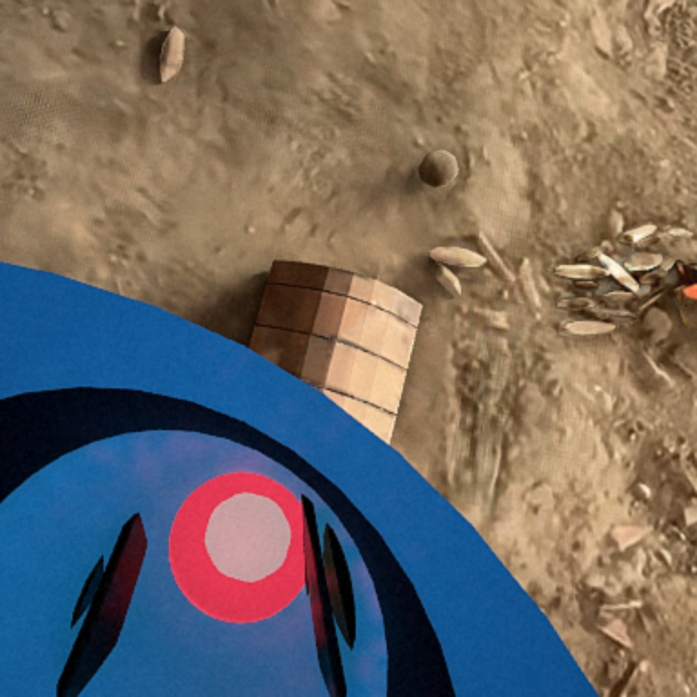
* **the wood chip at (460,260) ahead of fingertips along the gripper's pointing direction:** 20.2 cm
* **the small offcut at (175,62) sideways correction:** 4.2 cm left
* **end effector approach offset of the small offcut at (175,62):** 26.8 cm
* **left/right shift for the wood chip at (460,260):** 9.5 cm right
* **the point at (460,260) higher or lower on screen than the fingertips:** higher
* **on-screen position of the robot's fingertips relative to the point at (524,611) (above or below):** above
